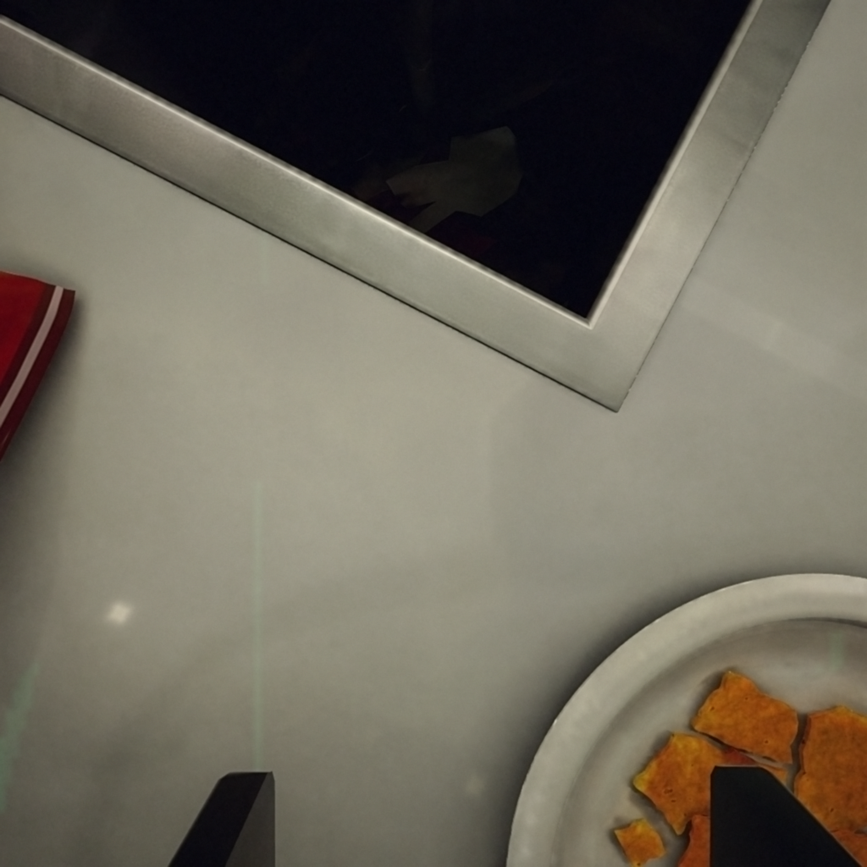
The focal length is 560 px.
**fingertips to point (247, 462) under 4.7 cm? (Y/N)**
N

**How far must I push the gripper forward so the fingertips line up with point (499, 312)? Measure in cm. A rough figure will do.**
Close to 7 cm.

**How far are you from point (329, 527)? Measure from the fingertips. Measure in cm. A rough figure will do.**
Something like 8 cm.

